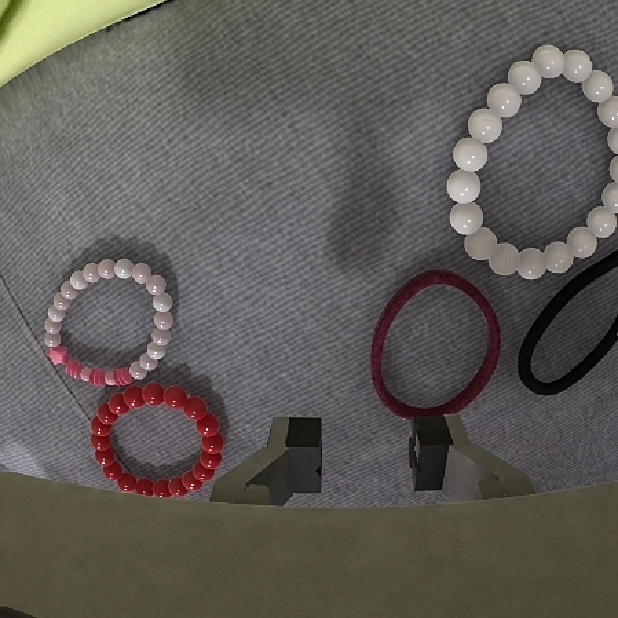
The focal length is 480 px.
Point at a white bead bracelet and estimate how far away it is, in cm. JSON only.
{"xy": [617, 203], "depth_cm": 14.6}
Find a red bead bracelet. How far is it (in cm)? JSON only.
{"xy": [211, 427], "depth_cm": 17.9}
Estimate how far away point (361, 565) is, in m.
0.076
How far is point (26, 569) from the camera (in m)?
0.066
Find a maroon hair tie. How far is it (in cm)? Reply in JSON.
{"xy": [430, 274], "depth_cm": 16.0}
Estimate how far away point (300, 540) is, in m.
0.082
